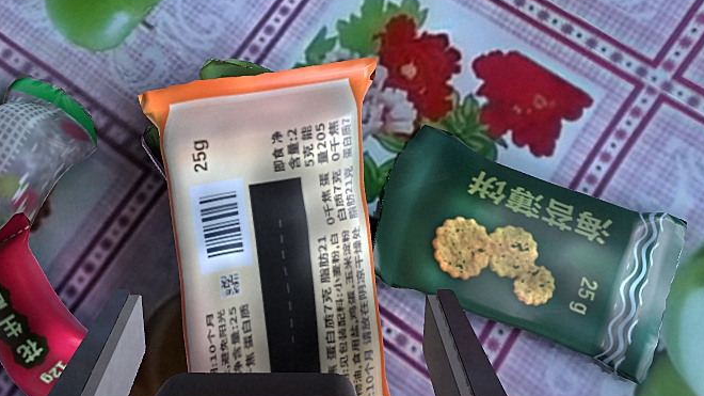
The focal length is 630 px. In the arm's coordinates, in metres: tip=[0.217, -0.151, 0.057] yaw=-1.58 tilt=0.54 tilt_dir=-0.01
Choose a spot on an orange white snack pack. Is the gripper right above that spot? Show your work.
Orange white snack pack: at (280, 248)
Spot straight below the gripper: (285, 319)
Offset right in the image ≈ -0.001 m
Offset up in the image ≈ 0.020 m
Image right, in the arm's axes = (cos(yaw), sin(yaw)) = (cos(-1.58), sin(-1.58)) = (-0.009, -1.000)
Image up, in the arm's axes = (-sin(yaw), cos(yaw)) = (1.000, -0.009)
Move = offset right × image right + offset up × image up = -0.001 × (-0.009, -1.000) + 0.020 × (1.000, -0.009) = (0.020, 0.001) m
Target = tip + move = (0.217, -0.151) + (0.020, 0.001) = (0.237, -0.150) m
Length of the move = √(0.020² + 0.001²) = 0.02002 m
Lined up (within 0.02 m)? 0.02002 ≥ 0.02, so no
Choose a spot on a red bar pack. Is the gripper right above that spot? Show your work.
Red bar pack: at (25, 313)
Spot straight below the gripper: (285, 319)
Offset right in the image ≈ -0.080 m
Offset up in the image ≈ 0.001 m
Image right, in the arm's axes = (cos(yaw), sin(yaw)) = (cos(-1.58), sin(-1.58)) = (-0.009, -1.000)
Image up, in the arm's axes = (-sin(yaw), cos(yaw)) = (1.000, -0.009)
Move = offset right × image right + offset up × image up = -0.080 × (-0.009, -1.000) + 0.001 × (1.000, -0.009) = (0.002, 0.080) m
Target = tip + move = (0.217, -0.151) + (0.002, 0.080) = (0.219, -0.071) m
Length of the move = √(0.002² + 0.080²) = 0.080 m
Lined up (within 0.02 m)? 0.080 ≥ 0.02, so no
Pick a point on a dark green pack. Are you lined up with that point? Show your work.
Dark green pack: at (426, 234)
Spot straight below the gripper: (285, 319)
Offset right in the image ≈ 0.047 m
Offset up in the image ≈ 0.025 m
Image right, in the arm's axes = (cos(yaw), sin(yaw)) = (cos(-1.58), sin(-1.58)) = (-0.009, -1.000)
Image up, in the arm's axes = (-sin(yaw), cos(yaw)) = (1.000, -0.009)
Move = offset right × image right + offset up × image up = 0.047 × (-0.009, -1.000) + 0.025 × (1.000, -0.009) = (0.025, -0.047) m
Target = tip + move = (0.217, -0.151) + (0.025, -0.047) = (0.242, -0.198) m
Length of the move = √(0.025² + (-0.047)²) = 0.053 m
Lined up (within 0.02 m)? 0.053 ≥ 0.02, so no
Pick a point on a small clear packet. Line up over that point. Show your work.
Small clear packet: at (28, 140)
Spot straight below the gripper: (285, 319)
Offset right in the image ≈ -0.086 m
Offset up in the image ≈ 0.056 m
Image right, in the arm's axes = (cos(yaw), sin(yaw)) = (cos(-1.58), sin(-1.58)) = (-0.009, -1.000)
Image up, in the arm's axes = (-sin(yaw), cos(yaw)) = (1.000, -0.009)
Move = offset right × image right + offset up × image up = -0.086 × (-0.009, -1.000) + 0.056 × (1.000, -0.009) = (0.057, 0.085) m
Target = tip + move = (0.217, -0.151) + (0.057, 0.085) = (0.274, -0.066) m
Length of the move = √(0.057² + 0.085²) = 0.102 m
Lined up to begin with (within 0.02 m)? 0.102 ≥ 0.02, so no
